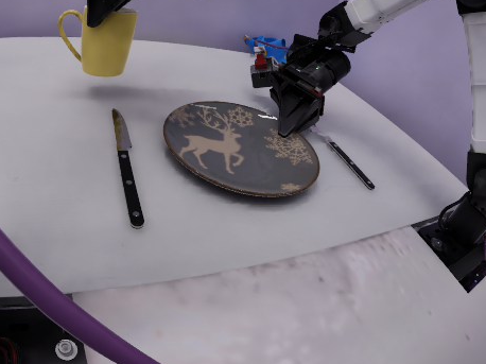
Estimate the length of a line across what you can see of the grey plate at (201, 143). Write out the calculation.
True size ≈ 21.3 cm
Opposite edges: (164, 123), (319, 174)
Size in pixels = sqrt((319 - 164)^2 + (174 - 123)^2) = 163 px
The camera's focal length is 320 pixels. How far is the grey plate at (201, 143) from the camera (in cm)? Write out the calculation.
Distance = focal length * true size / size in pixels = 320 * 21.3 / 163 = 41.8 cm
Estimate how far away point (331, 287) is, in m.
0.273
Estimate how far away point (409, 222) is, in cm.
40.5
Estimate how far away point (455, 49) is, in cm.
64.3
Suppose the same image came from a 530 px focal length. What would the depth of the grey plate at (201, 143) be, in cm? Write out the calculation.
Distance = focal length * true size / size in pixels = 530 * 21.3 / 163 = 69.3 cm
